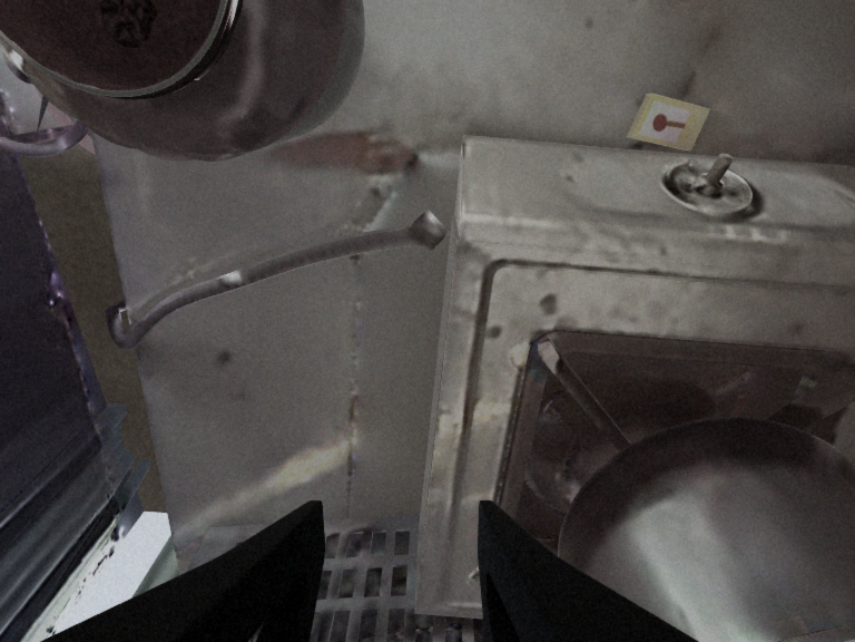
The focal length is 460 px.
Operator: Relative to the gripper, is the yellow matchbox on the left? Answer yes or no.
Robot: No
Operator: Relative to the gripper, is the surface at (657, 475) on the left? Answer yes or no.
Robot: No
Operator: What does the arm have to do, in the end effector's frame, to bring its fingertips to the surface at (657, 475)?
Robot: Right: 0.120 m; down: 0.059 m; forward: 0.113 m
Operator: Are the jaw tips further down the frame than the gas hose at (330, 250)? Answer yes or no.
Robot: Yes
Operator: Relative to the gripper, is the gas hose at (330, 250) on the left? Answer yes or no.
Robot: Yes
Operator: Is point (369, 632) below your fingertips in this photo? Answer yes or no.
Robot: Yes
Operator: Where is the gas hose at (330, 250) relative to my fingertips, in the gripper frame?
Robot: Left: 0.054 m; up: 0.044 m; forward: 0.193 m
